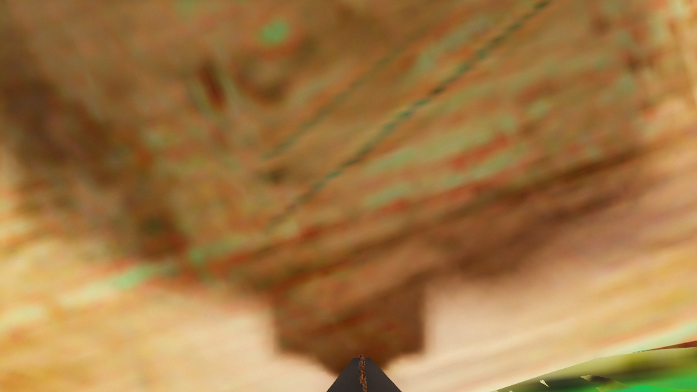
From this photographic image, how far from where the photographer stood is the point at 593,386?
0.128 meters

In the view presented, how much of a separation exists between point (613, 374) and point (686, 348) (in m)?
0.012

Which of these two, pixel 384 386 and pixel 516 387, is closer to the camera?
pixel 384 386

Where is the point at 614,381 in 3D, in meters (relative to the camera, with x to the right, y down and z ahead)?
(0.041, 0.029, 0.127)

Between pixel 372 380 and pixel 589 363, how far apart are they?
1.50 inches

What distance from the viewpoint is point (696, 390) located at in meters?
0.125

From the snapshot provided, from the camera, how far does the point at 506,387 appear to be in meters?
0.129

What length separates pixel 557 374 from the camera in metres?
0.129

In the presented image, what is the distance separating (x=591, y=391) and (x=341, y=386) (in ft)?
0.145

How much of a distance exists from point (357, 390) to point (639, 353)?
0.049 m

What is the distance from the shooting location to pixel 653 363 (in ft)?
0.418

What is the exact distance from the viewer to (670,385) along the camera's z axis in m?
0.128

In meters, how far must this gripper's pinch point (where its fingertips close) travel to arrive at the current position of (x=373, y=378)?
0.018

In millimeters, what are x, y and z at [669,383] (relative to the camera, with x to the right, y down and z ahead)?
(50, 29, 127)

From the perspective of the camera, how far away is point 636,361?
0.419 ft

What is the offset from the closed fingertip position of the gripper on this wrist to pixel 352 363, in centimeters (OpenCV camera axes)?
(-0.1, -0.2, -0.9)

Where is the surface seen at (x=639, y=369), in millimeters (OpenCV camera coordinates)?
(45, 27, 128)

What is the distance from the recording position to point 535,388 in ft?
0.423

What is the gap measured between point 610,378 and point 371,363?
3.8 cm

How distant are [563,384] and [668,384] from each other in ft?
0.053

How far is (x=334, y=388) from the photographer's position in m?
0.108
